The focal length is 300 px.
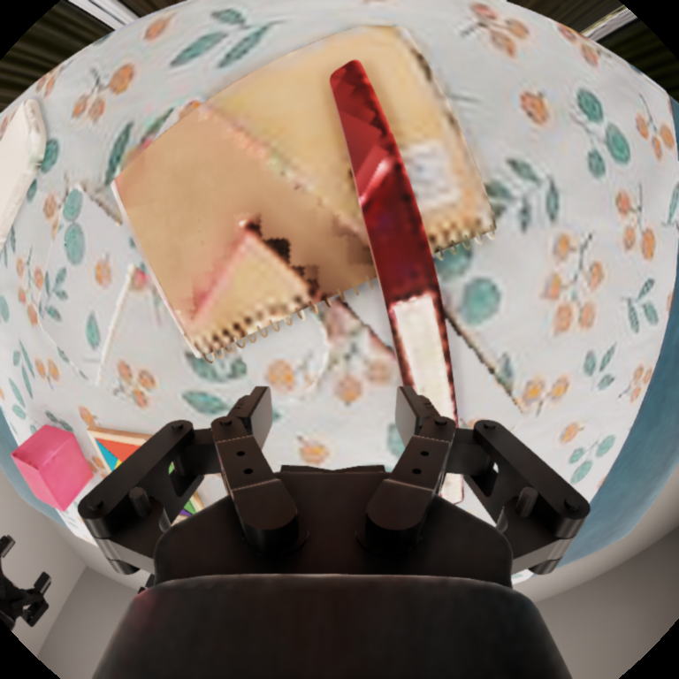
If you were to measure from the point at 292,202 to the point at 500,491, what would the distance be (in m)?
0.165

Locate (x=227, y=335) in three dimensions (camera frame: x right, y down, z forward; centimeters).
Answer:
(-7.1, -0.3, 18.4)

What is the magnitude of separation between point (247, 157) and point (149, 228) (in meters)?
0.078

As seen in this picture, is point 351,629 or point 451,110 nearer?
point 351,629

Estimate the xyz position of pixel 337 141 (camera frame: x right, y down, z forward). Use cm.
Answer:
(-0.1, -10.8, 14.2)

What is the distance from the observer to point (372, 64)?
0.403ft

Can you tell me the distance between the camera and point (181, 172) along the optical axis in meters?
0.148

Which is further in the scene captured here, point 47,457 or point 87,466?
point 87,466

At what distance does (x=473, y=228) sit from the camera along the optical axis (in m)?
0.156

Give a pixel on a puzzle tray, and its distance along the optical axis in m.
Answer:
[118,437], 0.226 m

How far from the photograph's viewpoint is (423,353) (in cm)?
17.0

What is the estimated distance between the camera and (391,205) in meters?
0.140

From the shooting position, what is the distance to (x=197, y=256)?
0.167 m

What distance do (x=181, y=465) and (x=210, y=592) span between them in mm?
90

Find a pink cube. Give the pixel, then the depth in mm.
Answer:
[63, 468], 215 mm

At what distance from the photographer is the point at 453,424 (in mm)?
104

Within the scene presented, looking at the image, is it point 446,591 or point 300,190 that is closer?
point 446,591

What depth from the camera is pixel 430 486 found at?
6.5 centimetres

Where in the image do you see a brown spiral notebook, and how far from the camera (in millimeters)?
[239,200], 155 millimeters

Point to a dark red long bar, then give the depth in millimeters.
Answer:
(401,244), 147 millimeters

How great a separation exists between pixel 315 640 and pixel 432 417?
102 mm
